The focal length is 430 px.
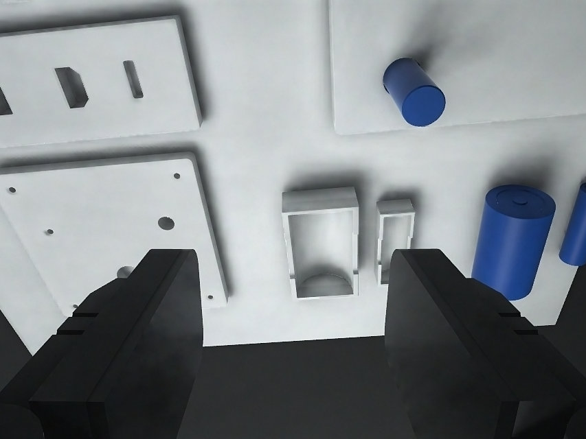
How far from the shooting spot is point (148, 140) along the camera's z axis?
22.1cm

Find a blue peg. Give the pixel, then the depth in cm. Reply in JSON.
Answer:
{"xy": [412, 96], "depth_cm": 16.0}

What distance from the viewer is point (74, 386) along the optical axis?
0.039 metres

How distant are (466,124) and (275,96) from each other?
9.8 cm

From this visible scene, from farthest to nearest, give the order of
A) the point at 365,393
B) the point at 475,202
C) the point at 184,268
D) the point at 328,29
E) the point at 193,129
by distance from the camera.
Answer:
the point at 365,393, the point at 475,202, the point at 193,129, the point at 328,29, the point at 184,268

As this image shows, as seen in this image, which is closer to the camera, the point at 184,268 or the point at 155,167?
the point at 184,268

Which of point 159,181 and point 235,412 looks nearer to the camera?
point 159,181

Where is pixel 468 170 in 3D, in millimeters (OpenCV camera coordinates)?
(95, -27, 234)

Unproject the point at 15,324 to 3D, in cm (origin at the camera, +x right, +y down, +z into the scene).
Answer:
(-19.7, 7.4, 30.0)

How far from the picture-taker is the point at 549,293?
29.0 cm

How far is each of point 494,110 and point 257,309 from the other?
0.615 ft

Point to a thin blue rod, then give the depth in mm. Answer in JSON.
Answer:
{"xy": [584, 236], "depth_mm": 244}

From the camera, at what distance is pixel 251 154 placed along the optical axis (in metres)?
0.226

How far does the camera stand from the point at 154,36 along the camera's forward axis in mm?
184

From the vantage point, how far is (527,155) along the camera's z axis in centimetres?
22.9

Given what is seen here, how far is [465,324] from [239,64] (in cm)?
17.8

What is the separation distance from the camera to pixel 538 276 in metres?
0.280

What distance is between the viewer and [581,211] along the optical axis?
0.780 ft

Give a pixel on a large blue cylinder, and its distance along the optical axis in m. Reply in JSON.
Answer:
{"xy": [522, 215], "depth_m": 0.216}

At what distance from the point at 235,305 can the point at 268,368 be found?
0.083 m
